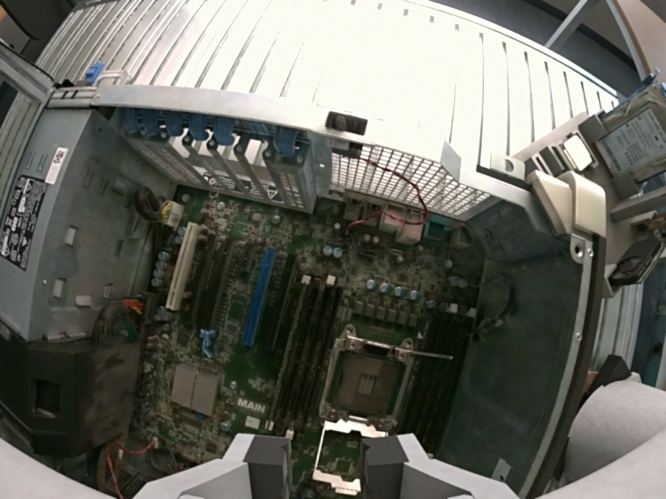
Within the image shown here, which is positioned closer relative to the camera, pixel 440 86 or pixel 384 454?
pixel 384 454

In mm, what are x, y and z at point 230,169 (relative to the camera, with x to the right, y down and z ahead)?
(-77, -60, 222)

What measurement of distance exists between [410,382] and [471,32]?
1.583 feet

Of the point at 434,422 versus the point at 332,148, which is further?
the point at 434,422

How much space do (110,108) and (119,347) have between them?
189mm

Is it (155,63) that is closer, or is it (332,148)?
(332,148)

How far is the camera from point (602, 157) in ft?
1.073

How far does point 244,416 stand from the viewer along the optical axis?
263 mm

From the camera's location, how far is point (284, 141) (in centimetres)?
17.5

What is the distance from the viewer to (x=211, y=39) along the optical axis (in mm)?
352

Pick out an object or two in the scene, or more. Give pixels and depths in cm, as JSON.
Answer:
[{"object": "silver cpu", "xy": [568, 147], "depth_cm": 30.9}]

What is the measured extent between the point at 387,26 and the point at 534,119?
0.790 ft

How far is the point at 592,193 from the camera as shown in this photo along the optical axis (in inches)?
5.59

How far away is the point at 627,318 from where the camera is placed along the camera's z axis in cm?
30.2

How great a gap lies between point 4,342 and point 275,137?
247 millimetres

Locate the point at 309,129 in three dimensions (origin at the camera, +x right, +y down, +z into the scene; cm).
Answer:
(-1.1, -5.8, 14.4)

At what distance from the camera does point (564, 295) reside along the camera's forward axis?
0.158 meters

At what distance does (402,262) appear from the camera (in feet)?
0.937
